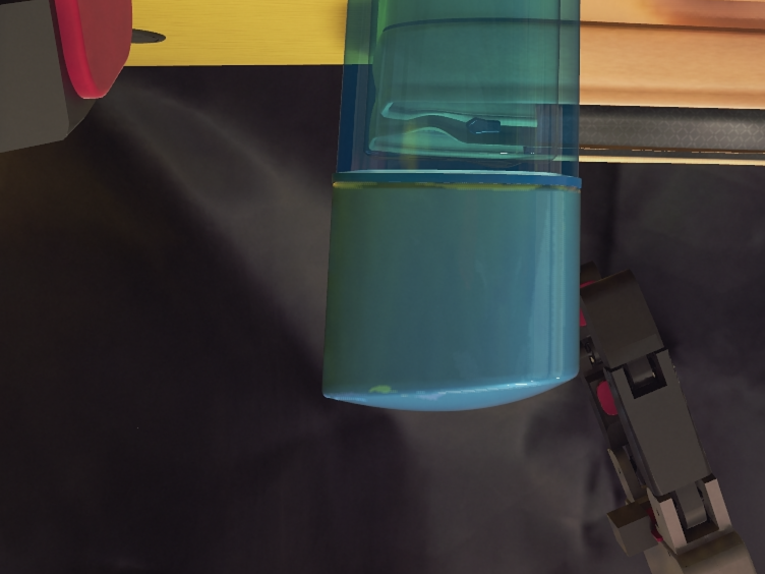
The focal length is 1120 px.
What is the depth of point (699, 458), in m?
0.733
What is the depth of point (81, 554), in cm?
67.7
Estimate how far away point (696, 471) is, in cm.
73.3
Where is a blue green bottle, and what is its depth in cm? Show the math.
Pixel: (436, 0)
Endpoints: (347, 5), (579, 5)
Size in the image = 579 - 347 = 232 px
True size ≈ 3.7 cm
Distance = focal length * true size / size in the image = 1120 * 3.7 / 232 = 17.9 cm
